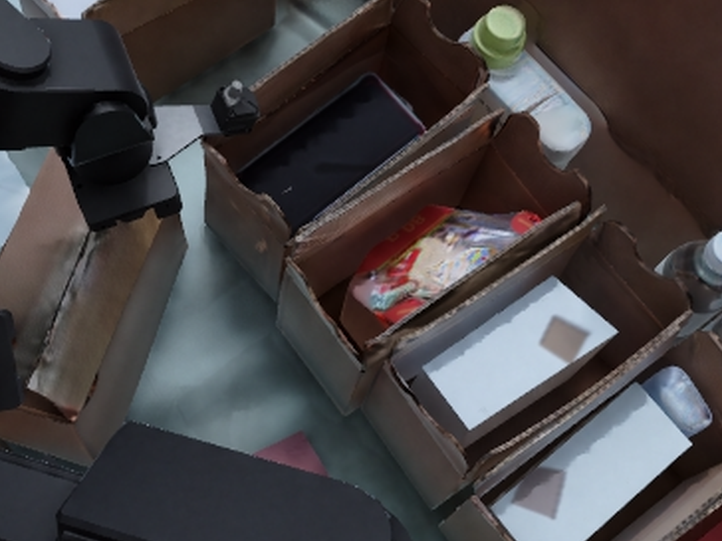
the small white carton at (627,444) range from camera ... 0.938 metres
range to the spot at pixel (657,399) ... 0.968 metres
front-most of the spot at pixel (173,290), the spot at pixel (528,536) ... the spot at pixel (528,536)
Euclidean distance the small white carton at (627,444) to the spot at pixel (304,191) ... 0.342 metres
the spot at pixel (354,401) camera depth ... 1.032 metres
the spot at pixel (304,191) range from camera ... 1.034 metres
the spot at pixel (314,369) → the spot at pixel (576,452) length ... 0.253 metres
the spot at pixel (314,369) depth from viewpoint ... 1.064 metres
